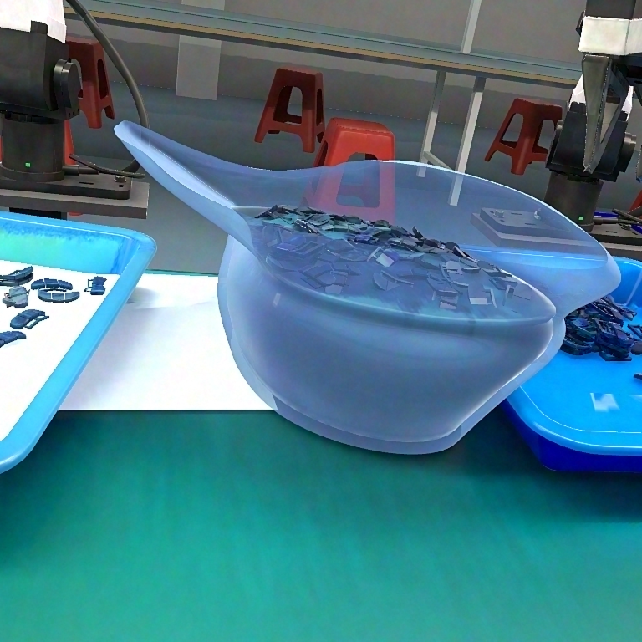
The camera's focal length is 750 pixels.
(1) Does the camera see the blue tray located at (50, 241) from a shorter distance than the translucent container located at (377, 358)?
Solution: no
(2) I'm trying to tell which is farther from the camera, point (384, 620) or point (587, 46). Use a full sentence.
Solution: When point (384, 620) and point (587, 46) are compared by camera distance, the farther is point (587, 46).
(3) How far would I have to move to get from the blue tray located at (50, 241) to the translucent container located at (377, 358) in a straight line? Use a full sentence.
Solution: The Euclidean distance from the blue tray located at (50, 241) to the translucent container located at (377, 358) measures 0.311 m.
